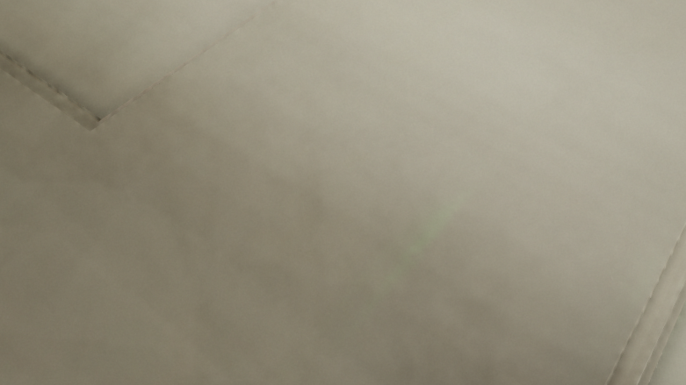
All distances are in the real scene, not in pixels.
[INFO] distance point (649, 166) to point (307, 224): 11.6 centimeters
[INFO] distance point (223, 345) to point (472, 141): 10.7 centimeters
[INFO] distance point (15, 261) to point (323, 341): 9.5 centimeters
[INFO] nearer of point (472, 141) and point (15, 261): point (15, 261)
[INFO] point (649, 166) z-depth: 18.8 centimeters
